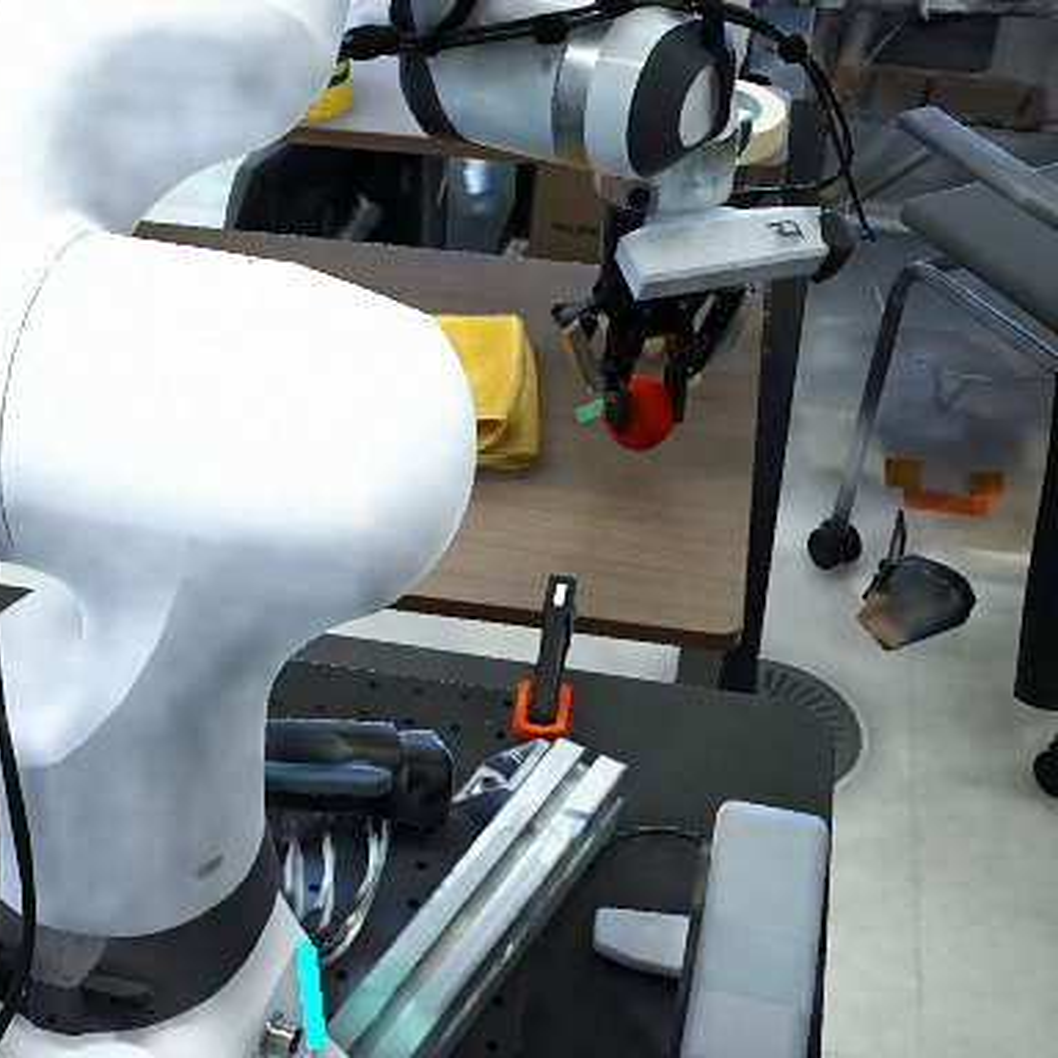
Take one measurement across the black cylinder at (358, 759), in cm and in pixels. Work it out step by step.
Actual size ≈ 4.7 cm
Opposite edges: (353, 815), (363, 722)
Size in the image = √((363 - 353)² + (815 - 722)²) = 94 px
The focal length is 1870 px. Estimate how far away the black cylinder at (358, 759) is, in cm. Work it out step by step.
Depth = focal length · actual size / size in the image = 1870 · 4.7 / 94 = 93.5 cm
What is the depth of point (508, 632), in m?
2.260
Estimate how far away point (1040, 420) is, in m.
2.615
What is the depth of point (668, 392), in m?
1.289
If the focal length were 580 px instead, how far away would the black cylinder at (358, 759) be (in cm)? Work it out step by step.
Depth = focal length · actual size / size in the image = 580 · 4.7 / 94 = 29.0 cm
